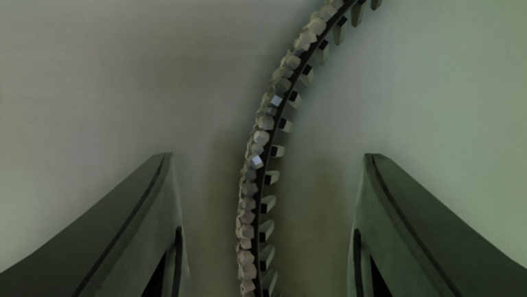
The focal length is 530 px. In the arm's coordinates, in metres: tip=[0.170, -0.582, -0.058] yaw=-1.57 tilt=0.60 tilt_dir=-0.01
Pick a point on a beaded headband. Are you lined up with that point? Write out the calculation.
Beaded headband: at (286, 70)
Where the gripper would land, going straight down: (263, 180)
Gap right in the image ≈ 0.004 m
Gap up in the image ≈ 0.020 m
Image right, in the arm's axes = (cos(yaw), sin(yaw)) = (cos(-1.57), sin(-1.57)) = (0.001, -1.000)
Image up, in the arm's axes = (-sin(yaw), cos(yaw)) = (1.000, 0.001)
Move = gap right × image right + gap up × image up = 0.004 × (0.001, -1.000) + 0.020 × (1.000, 0.001) = (0.020, -0.004) m
Goal = tip + move = (0.170, -0.582) + (0.020, -0.004) = (0.190, -0.586) m
Distance to move = √(0.020² + (-0.004)²) = 0.02040 m
Lined up (within 0.02 m)? 0.02040 ≥ 0.02, so no
